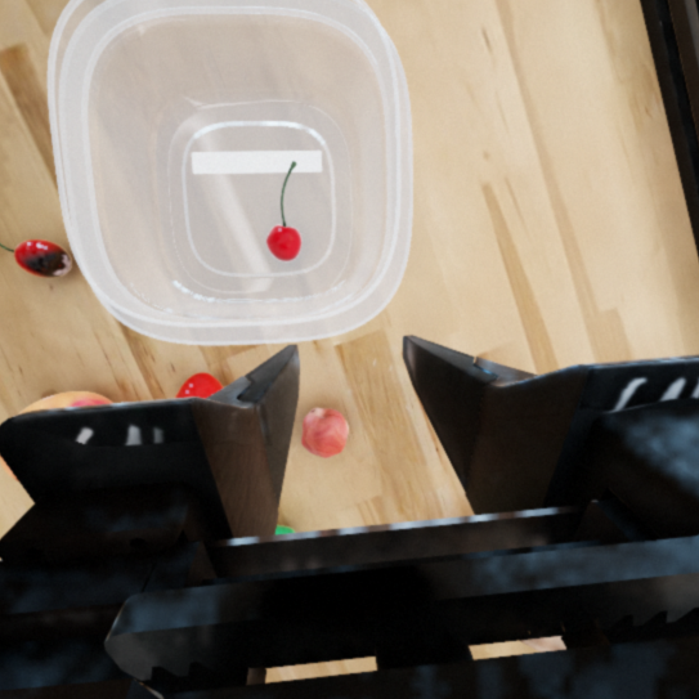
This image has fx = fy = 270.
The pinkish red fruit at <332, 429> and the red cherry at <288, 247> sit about 11.6 centimetres from each other.
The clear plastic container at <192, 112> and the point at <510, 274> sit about 24.2 centimetres from each other.
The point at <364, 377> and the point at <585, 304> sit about 17.2 centimetres from each other.
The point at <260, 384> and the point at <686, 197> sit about 31.7 centimetres from each other.
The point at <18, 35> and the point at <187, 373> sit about 23.4 centimetres from each other.
